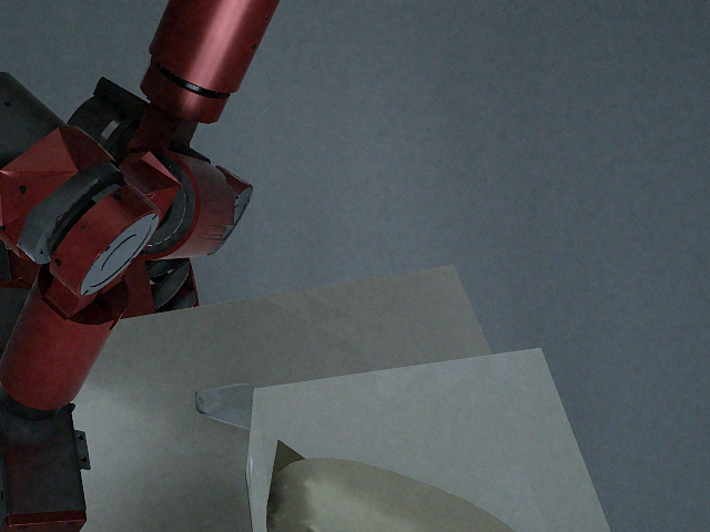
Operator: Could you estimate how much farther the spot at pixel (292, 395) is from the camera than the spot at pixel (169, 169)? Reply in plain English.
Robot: The distance from the camera to the spot at pixel (292, 395) exceeds that to the spot at pixel (169, 169) by 5.0 in.
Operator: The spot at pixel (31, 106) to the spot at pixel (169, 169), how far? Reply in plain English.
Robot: The real-world distance between the spot at pixel (31, 106) and the spot at pixel (169, 169) is approximately 5.6 in.
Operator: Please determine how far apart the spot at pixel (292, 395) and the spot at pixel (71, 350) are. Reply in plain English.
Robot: A string stretched from the spot at pixel (292, 395) to the spot at pixel (71, 350) would measure 10.0 in.
